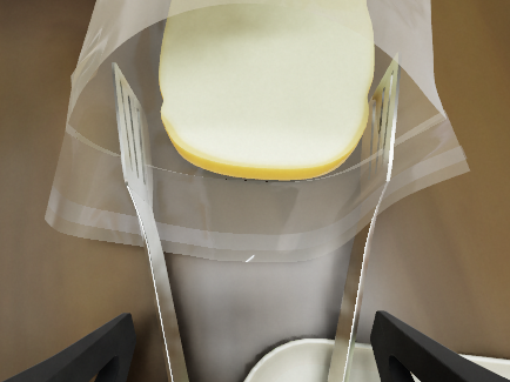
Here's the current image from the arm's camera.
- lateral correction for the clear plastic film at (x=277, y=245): right
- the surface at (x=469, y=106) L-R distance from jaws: right 11.3cm
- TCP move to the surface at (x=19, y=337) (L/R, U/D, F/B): left 10.7cm, down 2.7cm, forward 1.6cm
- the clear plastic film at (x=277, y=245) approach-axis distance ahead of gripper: 3.7cm
